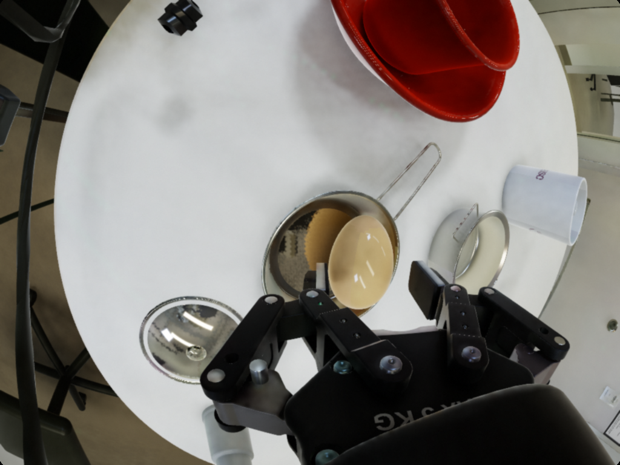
Work out how long the brown egg is. Report lengths in cm. Just the number.

6.2

How far into the scene is the brown egg, counting from the camera? Report lengths in cm. Just the number.

16.0

In the real world, how wide is the brown egg? Report lengths in cm. Just the number.

4.2

